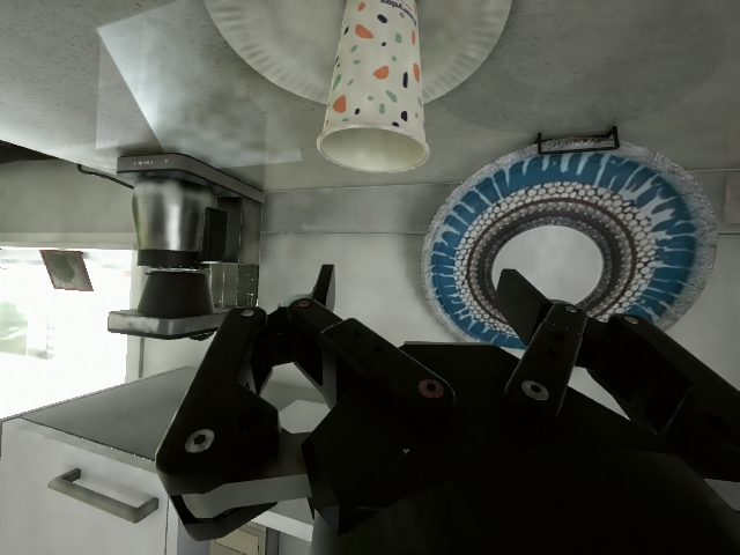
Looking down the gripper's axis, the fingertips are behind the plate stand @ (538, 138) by 11.7 in.
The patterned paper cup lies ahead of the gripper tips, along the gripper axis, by 3.2 in.
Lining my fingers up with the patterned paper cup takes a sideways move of 0.3 in to the left.
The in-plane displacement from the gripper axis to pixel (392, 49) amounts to 0.3 in to the left and 4.7 in up.
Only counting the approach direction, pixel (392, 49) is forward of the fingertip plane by 4.0 in.
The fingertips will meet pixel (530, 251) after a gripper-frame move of 10.1 in to the right, 4.7 in down and 12.7 in forward.
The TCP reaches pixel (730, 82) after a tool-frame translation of 13.4 in to the right, 4.4 in up and 7.8 in forward.
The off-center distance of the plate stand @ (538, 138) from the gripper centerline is 8.4 in to the right.
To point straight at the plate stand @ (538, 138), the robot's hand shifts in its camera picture up.
